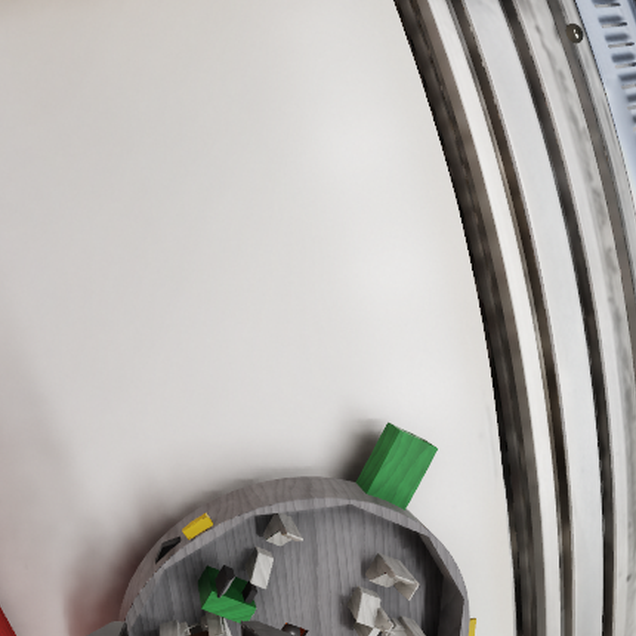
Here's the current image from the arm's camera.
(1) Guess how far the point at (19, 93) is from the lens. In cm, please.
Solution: 23.7
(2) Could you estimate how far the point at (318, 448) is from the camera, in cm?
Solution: 28.1
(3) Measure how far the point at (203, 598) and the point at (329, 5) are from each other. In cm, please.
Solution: 25.4
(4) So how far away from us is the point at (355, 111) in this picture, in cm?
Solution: 27.4
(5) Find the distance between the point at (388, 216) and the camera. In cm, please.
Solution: 28.1
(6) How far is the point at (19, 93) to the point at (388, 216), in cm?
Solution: 16.5
